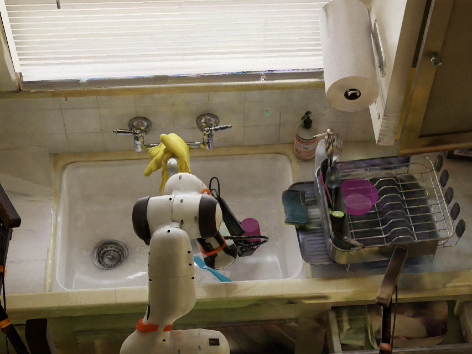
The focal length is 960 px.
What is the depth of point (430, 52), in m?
2.29
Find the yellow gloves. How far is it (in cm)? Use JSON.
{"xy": [155, 155], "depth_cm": 279.4}
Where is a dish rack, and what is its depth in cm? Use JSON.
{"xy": [416, 246], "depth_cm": 268.8}
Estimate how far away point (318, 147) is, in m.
2.87
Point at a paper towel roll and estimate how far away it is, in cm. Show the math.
Pixel: (347, 35)
Endpoints: (322, 57), (373, 52)
Size in the image = √((373 − 322)² + (57 − 52)²) = 51 px
Actual size ≈ 13.0 cm
Depth = focal length × actual size / size in the image = 960 × 13.0 / 51 = 244.7 cm
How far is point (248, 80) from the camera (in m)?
2.81
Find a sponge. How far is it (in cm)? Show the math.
Pixel: (299, 211)
Endpoints: (284, 207), (306, 207)
Size in the image = 306 − 284 = 22 px
Actual size ≈ 6.6 cm
Depth = focal length × actual size / size in the image = 960 × 6.6 / 22 = 288.0 cm
